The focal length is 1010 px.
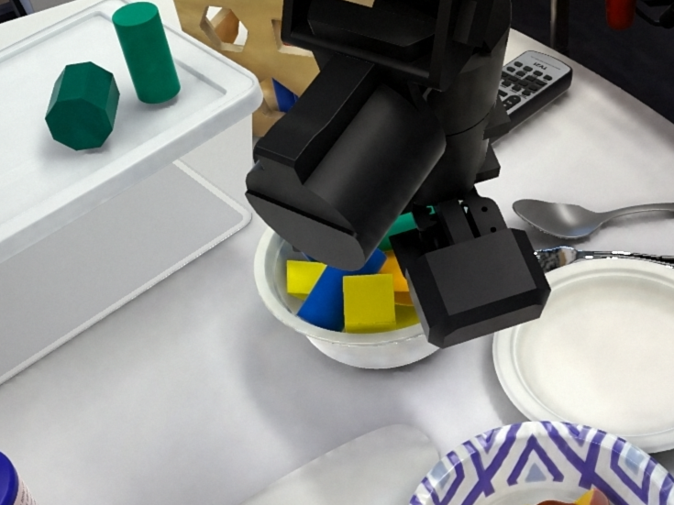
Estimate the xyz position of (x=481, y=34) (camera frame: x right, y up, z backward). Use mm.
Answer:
(52, 79, -362)

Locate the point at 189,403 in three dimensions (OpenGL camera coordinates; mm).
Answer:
(-93, -95, -642)

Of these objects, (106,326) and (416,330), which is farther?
(106,326)

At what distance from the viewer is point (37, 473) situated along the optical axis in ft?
2.036

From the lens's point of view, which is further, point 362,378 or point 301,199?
point 362,378

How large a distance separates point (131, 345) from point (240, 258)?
10.1cm

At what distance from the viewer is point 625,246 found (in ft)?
2.248

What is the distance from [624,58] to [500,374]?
1.683m

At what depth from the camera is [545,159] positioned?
2.506 feet

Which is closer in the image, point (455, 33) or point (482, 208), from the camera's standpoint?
point (455, 33)

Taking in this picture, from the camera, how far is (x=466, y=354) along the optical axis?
0.637 metres

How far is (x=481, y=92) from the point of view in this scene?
41.9cm

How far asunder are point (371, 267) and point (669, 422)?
0.196 meters

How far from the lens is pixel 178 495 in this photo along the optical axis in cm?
59.4

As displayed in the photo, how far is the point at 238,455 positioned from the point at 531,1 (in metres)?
1.941

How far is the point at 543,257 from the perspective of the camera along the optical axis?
68.5 centimetres

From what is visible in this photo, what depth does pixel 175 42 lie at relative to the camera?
72.8 centimetres

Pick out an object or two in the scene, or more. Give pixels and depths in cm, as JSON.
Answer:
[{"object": "green cylinder", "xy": [154, 56], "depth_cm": 65.0}, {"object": "silver spoon", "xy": [580, 217], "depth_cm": 70.7}]
